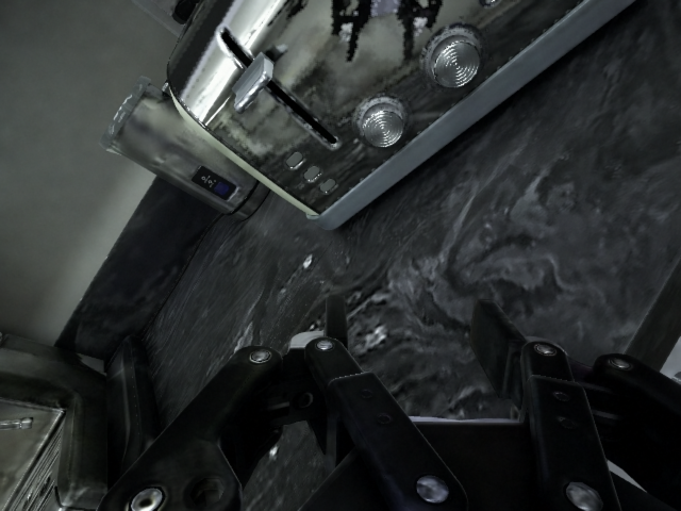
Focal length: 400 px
When the surface at <466, 160> and the surface at <67, 399> are compared by camera distance, the farther is the surface at <67, 399>.
The range from the camera to the surface at <433, 160> is 11.9 inches.
The picture puts the surface at <326, 111> at a depth of 10.5 inches.
The distance between the lens and the surface at <367, 127> is 10.4 inches.
The surface at <304, 194> appears at a camera distance of 12.4 inches.
Between the surface at <326, 111> and the surface at <466, 160>, the distance is 4.0 inches.
The actual distance between the surface at <367, 127> and the surface at <304, 194> is close to 3.1 inches.
